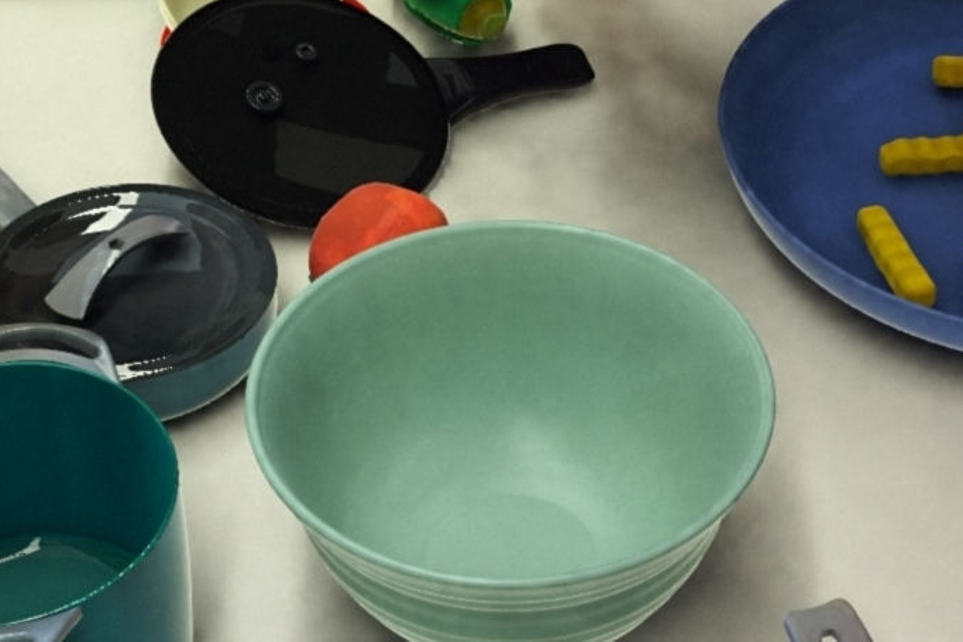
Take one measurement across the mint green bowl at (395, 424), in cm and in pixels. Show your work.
Physical size ≈ 16.4 cm
Edge pixels: (247, 431), (772, 431)
Size in pixels = 772 - 247 = 525 px
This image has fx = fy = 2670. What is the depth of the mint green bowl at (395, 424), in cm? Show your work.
Distance = focal length · physical size / size in pixels = 2670 · 16.4 / 525 = 83.4 cm
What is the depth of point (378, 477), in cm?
90.7
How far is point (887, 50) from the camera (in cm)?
111.4
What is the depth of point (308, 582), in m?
0.899
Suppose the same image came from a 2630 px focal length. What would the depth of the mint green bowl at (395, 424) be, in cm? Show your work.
Distance = focal length · physical size / size in pixels = 2630 · 16.4 / 525 = 82.2 cm
